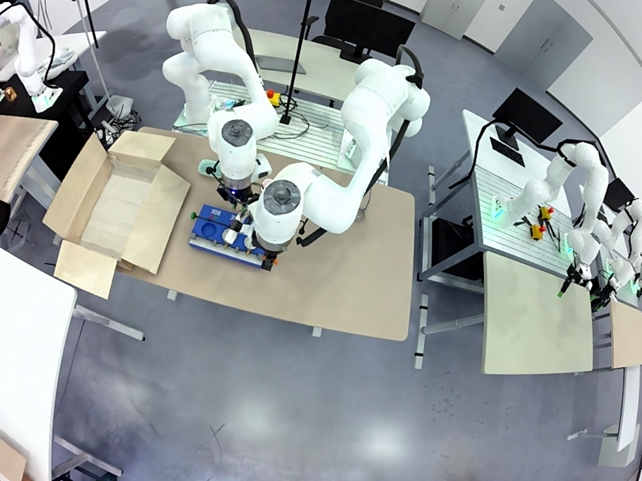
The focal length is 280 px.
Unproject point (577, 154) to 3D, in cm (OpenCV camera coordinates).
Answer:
(109.0, -36.6, 81.8)

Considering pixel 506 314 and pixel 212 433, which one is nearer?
pixel 506 314

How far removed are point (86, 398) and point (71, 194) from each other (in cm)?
144.4

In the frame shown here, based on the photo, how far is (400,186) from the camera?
7.569 feet

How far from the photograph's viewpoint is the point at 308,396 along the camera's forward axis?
1544 millimetres

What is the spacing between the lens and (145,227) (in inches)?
29.82

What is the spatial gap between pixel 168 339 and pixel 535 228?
7.708 ft

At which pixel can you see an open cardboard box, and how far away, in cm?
(140, 149), 81.6 cm

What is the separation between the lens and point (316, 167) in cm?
107.1

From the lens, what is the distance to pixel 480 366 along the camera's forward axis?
72.91 inches

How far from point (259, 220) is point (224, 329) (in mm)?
1286

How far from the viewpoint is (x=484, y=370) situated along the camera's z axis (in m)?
1.01

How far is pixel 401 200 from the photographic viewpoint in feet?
3.63

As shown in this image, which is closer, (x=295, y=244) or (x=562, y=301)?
(x=295, y=244)

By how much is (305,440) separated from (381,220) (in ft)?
4.53

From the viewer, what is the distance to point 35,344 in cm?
57.3

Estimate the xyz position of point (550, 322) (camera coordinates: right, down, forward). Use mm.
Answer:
(1298, 467, 1196)
